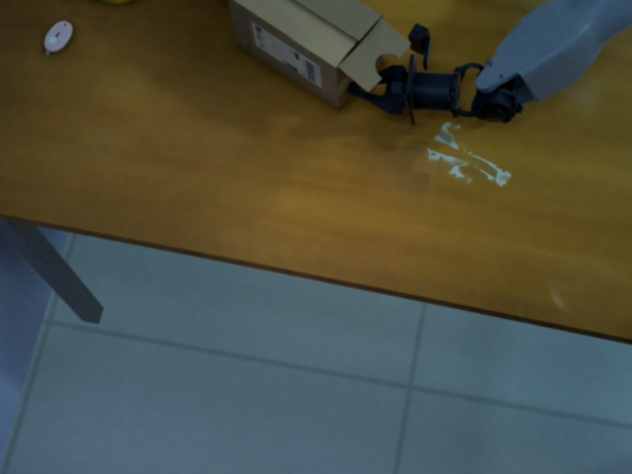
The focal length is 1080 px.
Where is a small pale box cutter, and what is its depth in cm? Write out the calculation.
Pixel: (60, 33)
Opposite edges: (46, 51), (69, 22)
Apparent span = sqrt((69 - 46)^2 + (51 - 22)^2) = 37 px
Actual span ≈ 6.0 cm
Depth = focal length * actual span / apparent span = 1080 * 6.0 / 37 = 175.1 cm
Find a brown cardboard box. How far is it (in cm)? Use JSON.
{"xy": [291, 38], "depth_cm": 157.6}
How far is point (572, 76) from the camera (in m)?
1.586
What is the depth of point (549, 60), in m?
1.532
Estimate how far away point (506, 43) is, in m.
1.569
